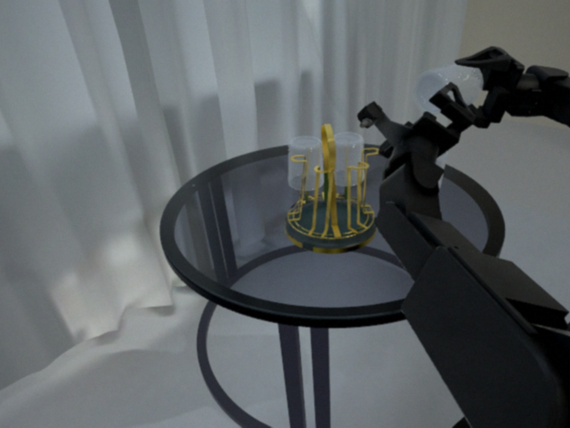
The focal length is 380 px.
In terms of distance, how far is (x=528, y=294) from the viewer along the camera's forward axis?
307 millimetres

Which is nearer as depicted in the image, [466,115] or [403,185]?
[403,185]

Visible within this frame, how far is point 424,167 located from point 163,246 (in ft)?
1.78

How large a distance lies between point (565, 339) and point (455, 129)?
0.36 meters

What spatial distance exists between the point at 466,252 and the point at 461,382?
0.12 meters

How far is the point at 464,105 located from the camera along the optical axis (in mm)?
533

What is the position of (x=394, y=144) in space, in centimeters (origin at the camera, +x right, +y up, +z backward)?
(17.0, 10.7, -57.0)

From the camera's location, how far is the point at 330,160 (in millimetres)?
696

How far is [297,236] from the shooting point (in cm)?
76.5

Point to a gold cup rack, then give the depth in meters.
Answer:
(330,195), 0.706 meters

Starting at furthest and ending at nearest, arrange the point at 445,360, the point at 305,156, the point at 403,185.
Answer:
the point at 305,156, the point at 403,185, the point at 445,360

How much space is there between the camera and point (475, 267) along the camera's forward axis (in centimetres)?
31.9

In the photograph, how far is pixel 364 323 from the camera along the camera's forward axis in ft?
1.95

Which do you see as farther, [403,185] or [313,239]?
[313,239]

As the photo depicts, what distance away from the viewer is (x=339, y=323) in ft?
1.95

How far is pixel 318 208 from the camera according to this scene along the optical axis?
86.7cm

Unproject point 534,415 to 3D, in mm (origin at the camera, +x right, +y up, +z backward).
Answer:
(155, -124, -226)

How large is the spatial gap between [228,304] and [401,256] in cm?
33.1
